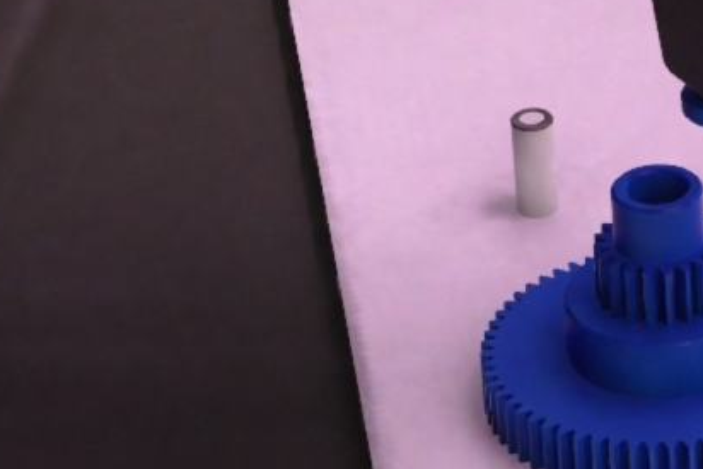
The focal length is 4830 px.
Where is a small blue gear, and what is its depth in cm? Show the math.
Pixel: (635, 258)
Opposite edges: (656, 163), (663, 321)
Size in the image = sqrt((663 - 656)^2 + (321 - 163)^2) = 158 px
True size: about 2.6 cm
Distance = focal length * true size / size in the image = 4830 * 2.6 / 158 = 79.5 cm
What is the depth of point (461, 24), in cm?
92.8
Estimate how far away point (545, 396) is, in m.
0.80
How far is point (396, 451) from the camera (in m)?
0.81
